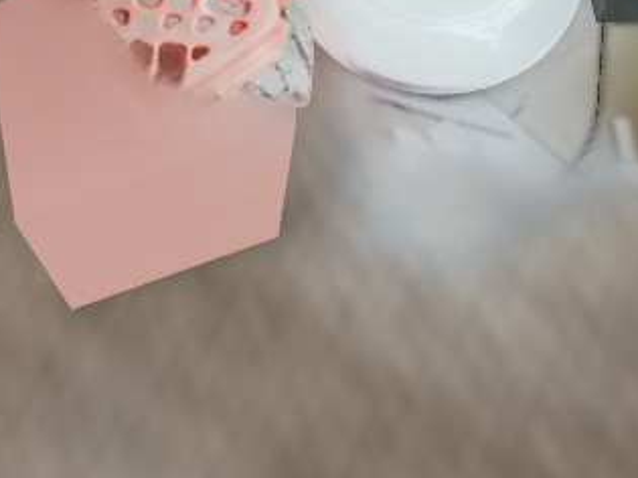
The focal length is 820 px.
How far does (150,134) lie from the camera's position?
69.0 centimetres

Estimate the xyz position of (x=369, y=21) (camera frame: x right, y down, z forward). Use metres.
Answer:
(0.056, -0.257, 1.014)

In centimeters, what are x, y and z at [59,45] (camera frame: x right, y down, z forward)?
(-23.0, -17.2, 71.3)

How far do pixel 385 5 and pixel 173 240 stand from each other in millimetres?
406

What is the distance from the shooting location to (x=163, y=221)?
0.773 m

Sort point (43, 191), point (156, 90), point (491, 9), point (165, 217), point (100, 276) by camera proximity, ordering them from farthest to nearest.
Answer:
point (491, 9) > point (100, 276) > point (165, 217) > point (156, 90) > point (43, 191)

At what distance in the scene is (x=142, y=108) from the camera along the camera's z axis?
698 mm

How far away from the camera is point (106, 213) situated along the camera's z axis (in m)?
0.706

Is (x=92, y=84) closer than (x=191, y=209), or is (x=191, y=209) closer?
(x=92, y=84)

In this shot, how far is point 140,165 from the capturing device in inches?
26.72

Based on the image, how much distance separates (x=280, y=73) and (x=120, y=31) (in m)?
0.148

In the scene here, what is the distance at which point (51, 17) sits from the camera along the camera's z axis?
2.374ft

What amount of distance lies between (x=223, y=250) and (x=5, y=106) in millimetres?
308

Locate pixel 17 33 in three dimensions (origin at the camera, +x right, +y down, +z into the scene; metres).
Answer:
(-0.270, -0.184, 0.715)

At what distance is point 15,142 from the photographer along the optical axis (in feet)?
2.215

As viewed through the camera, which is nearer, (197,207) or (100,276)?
(197,207)

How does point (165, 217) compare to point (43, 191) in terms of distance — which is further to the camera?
point (165, 217)

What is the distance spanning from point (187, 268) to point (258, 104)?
0.903ft

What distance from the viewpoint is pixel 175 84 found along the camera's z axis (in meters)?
0.710

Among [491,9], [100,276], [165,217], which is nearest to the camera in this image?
[165,217]

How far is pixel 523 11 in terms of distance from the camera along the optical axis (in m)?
1.035

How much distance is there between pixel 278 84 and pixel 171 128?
101mm

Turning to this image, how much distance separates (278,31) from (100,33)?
0.519 feet
